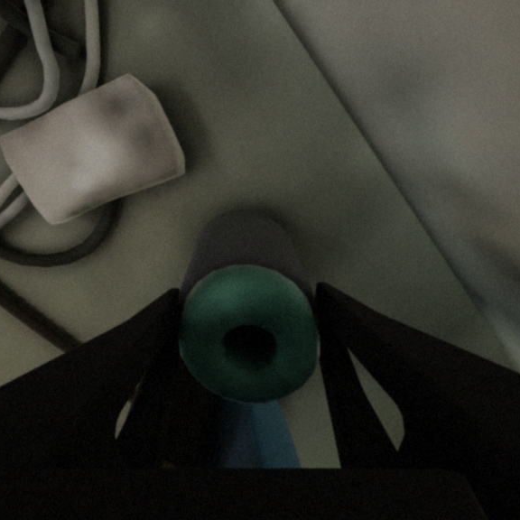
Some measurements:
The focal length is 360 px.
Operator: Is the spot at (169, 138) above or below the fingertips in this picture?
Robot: Above.
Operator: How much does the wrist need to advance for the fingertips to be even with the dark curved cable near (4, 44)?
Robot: ~10.0 centimeters.
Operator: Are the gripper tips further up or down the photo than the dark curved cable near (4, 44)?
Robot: Down.
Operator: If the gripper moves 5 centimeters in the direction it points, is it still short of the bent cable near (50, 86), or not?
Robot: Yes.
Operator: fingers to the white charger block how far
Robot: ~10.3 centimeters.
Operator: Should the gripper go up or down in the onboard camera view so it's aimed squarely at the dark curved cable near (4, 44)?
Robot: Up.
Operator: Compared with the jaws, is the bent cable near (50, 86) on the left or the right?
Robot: Left.
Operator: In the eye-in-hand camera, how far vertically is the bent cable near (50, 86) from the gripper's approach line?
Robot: Up by 5.8 centimeters.
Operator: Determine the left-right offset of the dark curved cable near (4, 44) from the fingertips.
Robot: Left by 11.3 centimeters.
